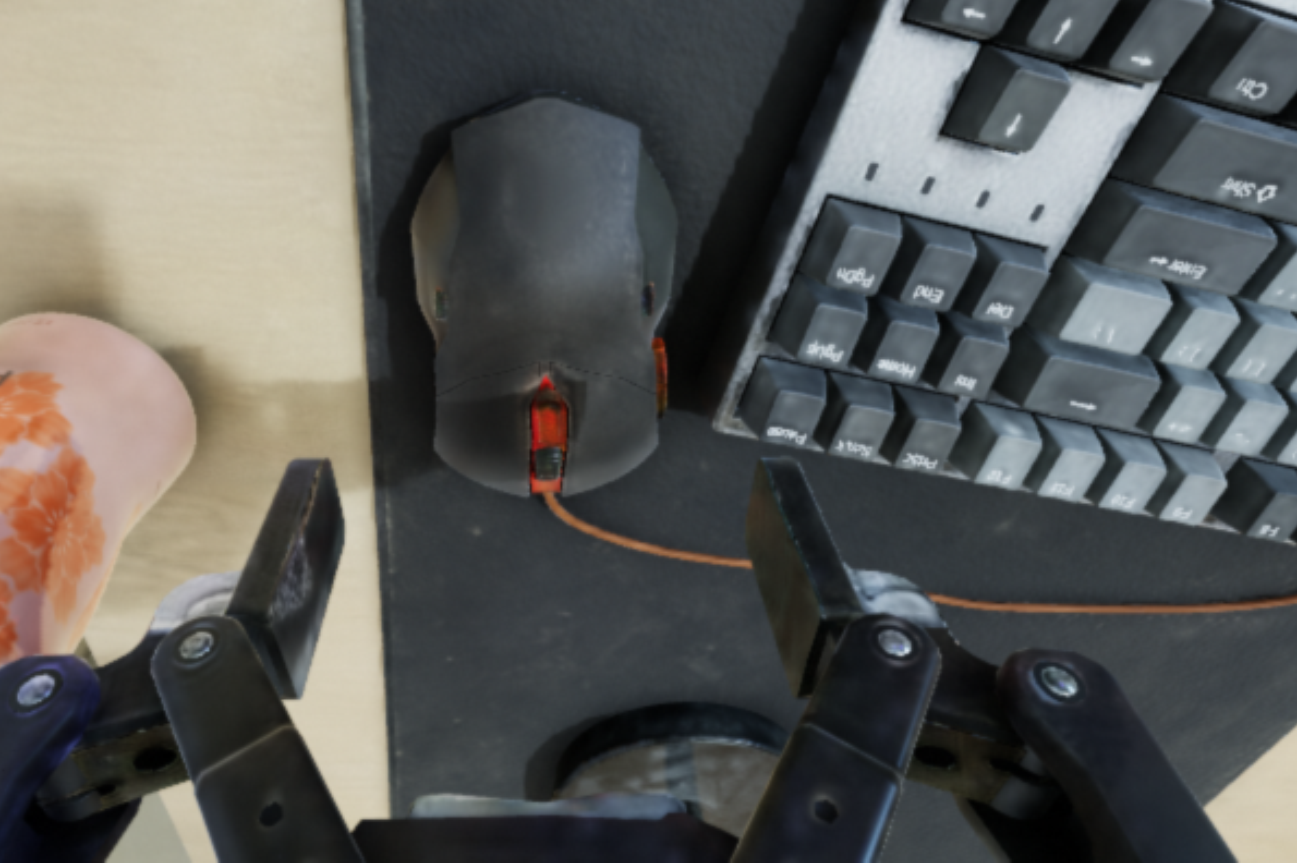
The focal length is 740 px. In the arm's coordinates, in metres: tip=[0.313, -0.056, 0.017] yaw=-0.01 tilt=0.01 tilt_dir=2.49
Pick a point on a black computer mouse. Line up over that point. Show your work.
Black computer mouse: pixel (594, 247)
Where the gripper would land: (545, 360)
Gap right in the image ≈ 0.011 m
Gap up in the image ≈ 0.030 m
Image right, in the arm's axes = (cos(yaw), sin(yaw)) = (cos(-0.01), sin(-0.01)) = (1.000, -0.010)
Image up, in the arm's axes = (-sin(yaw), cos(yaw)) = (0.010, 1.000)
Move = gap right × image right + gap up × image up = 0.011 × (1.000, -0.010) + 0.030 × (0.010, 1.000) = (0.011, 0.030) m
Goal = tip + move = (0.313, -0.056) + (0.011, 0.030) = (0.324, -0.026) m
Distance to move = √(0.011² + 0.030²) = 0.032 m
Already lined up (within 0.02 m)? 0.032 ≥ 0.02, so no
